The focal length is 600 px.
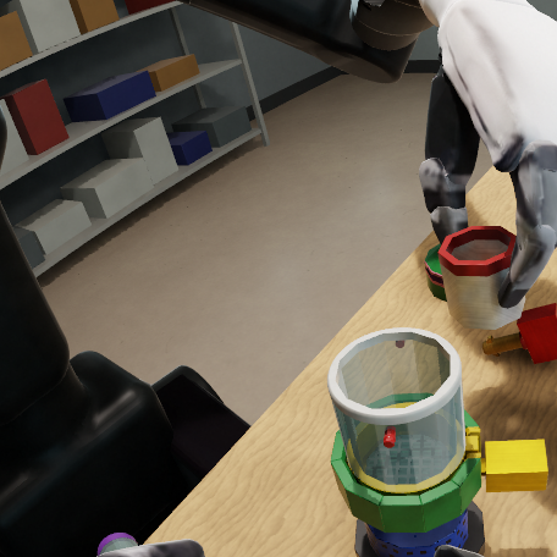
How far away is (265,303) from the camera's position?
194.1 cm

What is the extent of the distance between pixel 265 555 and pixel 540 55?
278 millimetres

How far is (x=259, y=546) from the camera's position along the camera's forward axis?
0.965 feet

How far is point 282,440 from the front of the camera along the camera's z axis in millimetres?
358

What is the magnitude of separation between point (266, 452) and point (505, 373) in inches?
6.25

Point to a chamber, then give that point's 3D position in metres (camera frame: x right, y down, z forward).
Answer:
(391, 403), at (0.049, 0.054, 0.250)

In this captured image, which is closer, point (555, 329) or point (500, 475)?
point (500, 475)

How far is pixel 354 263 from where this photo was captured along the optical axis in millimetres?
2017

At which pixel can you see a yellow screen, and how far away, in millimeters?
[500,468], 221 millimeters

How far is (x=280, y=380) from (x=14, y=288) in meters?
1.175

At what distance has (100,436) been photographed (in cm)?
56.8

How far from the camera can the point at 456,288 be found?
0.868 feet

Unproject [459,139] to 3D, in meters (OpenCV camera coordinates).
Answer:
(0.087, -0.069, 0.278)

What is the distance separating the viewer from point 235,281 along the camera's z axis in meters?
2.119

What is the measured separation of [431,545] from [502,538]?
2.07 inches

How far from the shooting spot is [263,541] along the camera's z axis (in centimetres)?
29.6

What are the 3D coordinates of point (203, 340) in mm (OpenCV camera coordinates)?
(-235, 191, 1854)

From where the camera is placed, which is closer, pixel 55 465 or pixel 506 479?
pixel 506 479
